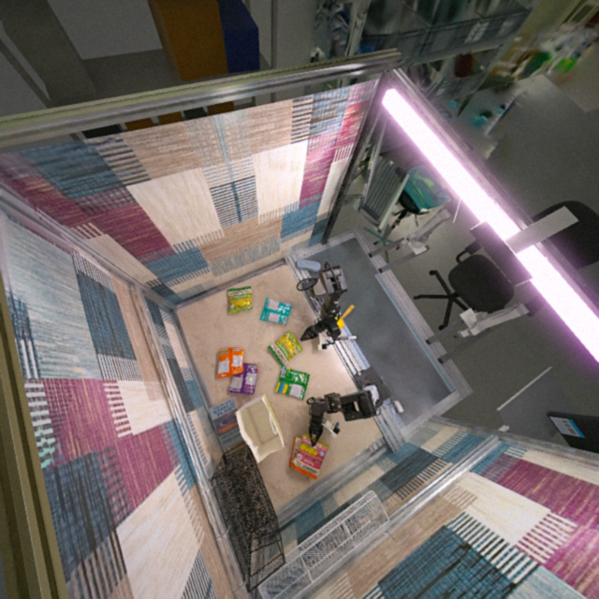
How far is the snack bag at column 304, row 456 from me, looking through this camera?
Answer: Approximately 1072 mm.
distance from the snack bag at column 304, row 456 to the white wire basket at column 306, row 549?
Answer: Around 350 mm.
If I'm looking through this camera, how far away is the white wire basket at column 306, row 549?
Answer: 727 mm from the camera.
Work out how far the paper bag at column 263, row 434 is from pixel column 310, row 401.
Answer: 278 mm
Which one is deeper in the image, the black mesh shelf rack at column 241, row 549 or the paper bag at column 263, row 434?
Answer: The paper bag sits farther back.
which one closer to camera, pixel column 363, row 65 or pixel column 36, row 442?
Answer: Closer: pixel column 36, row 442
Is pixel column 3, row 520 farther from the camera than pixel column 266, row 416? (Y/N)
Answer: N
